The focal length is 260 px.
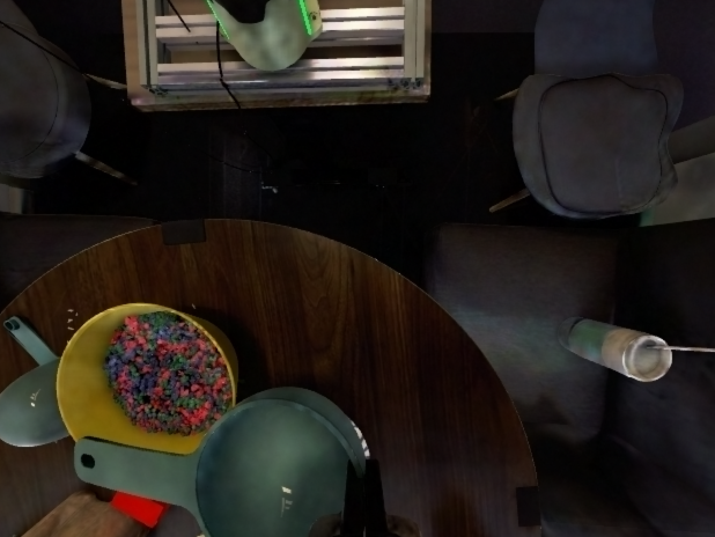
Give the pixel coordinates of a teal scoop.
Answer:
[41, 414]

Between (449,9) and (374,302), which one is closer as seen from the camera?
(374,302)

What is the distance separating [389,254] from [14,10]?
163.1cm

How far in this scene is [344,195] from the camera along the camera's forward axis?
1368 mm

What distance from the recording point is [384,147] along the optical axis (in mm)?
1345

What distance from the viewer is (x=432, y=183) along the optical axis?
1343 mm

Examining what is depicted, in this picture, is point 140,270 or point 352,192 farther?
point 352,192

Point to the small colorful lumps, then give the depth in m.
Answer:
(164, 325), 0.277 m

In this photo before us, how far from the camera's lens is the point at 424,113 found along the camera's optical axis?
132.6 cm

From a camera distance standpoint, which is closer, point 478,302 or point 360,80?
point 360,80

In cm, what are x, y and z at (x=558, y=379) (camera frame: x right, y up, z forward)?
(78.3, -43.1, 101.6)

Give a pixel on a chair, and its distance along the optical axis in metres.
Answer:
[616,107], 0.820 metres

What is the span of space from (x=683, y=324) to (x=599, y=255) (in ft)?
0.994

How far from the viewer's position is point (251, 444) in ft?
0.484

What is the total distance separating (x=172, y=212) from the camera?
1418 millimetres

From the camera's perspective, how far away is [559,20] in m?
0.847

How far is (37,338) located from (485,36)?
6.114 feet

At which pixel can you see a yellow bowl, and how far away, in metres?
(85, 379), 0.274 metres

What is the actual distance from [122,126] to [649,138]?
89.26 inches

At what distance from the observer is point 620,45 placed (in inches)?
33.38

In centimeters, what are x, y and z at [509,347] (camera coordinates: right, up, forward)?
(59.4, -30.9, 101.9)
